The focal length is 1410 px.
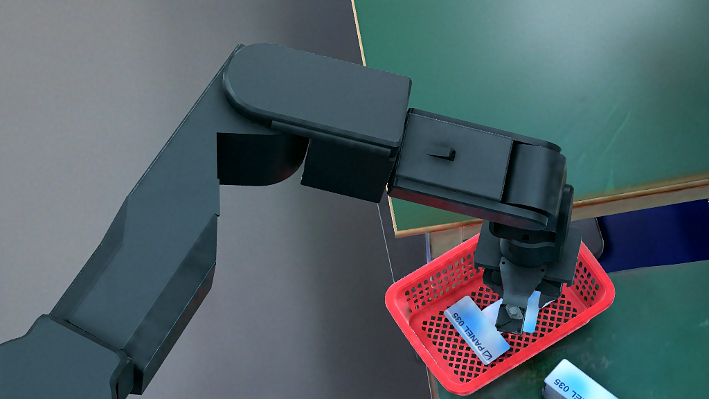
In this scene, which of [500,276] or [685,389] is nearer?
[500,276]

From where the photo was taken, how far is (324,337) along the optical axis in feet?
7.99

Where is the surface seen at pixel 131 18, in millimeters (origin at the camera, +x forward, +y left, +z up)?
(2848, 450, 366)

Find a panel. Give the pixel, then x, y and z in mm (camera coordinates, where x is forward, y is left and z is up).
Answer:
(464, 318), at (1608, -125, -136)

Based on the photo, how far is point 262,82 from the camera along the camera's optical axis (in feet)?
4.08

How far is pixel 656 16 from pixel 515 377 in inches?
21.59

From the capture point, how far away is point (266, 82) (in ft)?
4.08

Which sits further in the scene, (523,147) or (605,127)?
(605,127)

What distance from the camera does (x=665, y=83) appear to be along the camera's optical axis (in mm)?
1770

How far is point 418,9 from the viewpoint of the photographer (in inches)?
73.39

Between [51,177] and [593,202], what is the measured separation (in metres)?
1.29

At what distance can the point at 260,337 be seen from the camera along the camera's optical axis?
2446 mm

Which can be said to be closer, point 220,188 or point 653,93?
point 653,93

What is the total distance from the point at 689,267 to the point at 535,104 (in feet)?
0.95

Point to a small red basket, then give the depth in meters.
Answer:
(421,341), 1.601 meters

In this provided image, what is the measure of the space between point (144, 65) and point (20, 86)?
9.74 inches

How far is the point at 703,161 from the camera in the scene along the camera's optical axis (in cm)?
170.6

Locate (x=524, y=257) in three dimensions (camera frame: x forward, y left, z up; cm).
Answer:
(139.0, -16.8, -5.7)

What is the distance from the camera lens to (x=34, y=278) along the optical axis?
2545 mm
